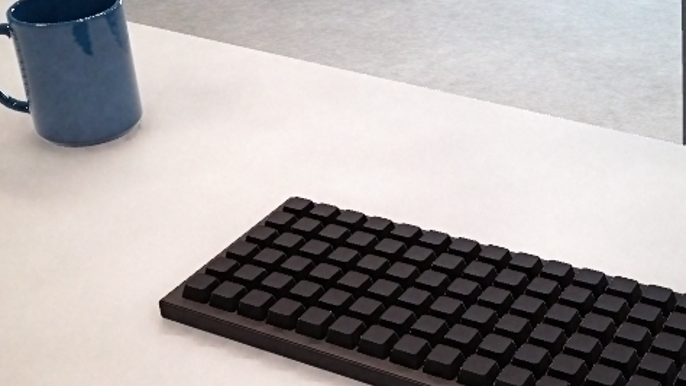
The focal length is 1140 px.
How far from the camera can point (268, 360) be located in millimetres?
596

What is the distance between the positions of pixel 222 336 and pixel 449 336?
0.13 metres

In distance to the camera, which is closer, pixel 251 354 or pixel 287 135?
pixel 251 354

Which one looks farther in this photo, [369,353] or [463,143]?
[463,143]

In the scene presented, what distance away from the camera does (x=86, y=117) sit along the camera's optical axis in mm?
823

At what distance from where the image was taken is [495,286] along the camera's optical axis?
609 mm

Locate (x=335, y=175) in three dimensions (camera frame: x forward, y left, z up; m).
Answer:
(0.770, 0.005, 0.012)

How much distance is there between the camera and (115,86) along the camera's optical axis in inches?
32.49

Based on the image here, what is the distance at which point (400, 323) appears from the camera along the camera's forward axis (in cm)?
58.2

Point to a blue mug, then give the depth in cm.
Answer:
(94,77), 81.3 cm

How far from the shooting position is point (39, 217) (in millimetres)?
751

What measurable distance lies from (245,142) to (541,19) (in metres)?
2.26

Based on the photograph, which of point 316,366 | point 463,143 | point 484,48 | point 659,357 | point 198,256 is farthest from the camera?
point 484,48

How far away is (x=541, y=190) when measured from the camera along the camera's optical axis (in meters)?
0.73

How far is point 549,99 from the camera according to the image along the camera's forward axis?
8.338 ft

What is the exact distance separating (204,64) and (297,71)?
83 mm

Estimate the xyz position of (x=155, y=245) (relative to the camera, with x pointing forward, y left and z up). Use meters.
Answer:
(0.709, 0.115, -0.032)

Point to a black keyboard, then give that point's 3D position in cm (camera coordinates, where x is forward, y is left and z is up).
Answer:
(572,379), at (53.4, -10.9, -8.9)

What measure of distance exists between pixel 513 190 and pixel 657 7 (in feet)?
7.91
